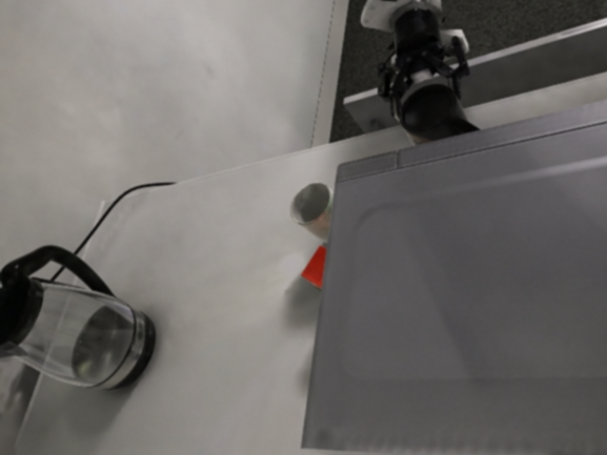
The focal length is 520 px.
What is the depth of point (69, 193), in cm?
117.3
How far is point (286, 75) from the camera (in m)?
2.074
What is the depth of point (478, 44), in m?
2.110
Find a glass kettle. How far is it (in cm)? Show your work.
Pixel: (55, 315)
Edge pixels: (47, 374), (88, 266)
Apparent span = √((88 − 47)² + (374 − 266)²) = 116 px
Actual span ≈ 19.4 cm
Distance from the camera = focal length × actual span / apparent span = 520 × 19.4 / 116 = 87.0 cm
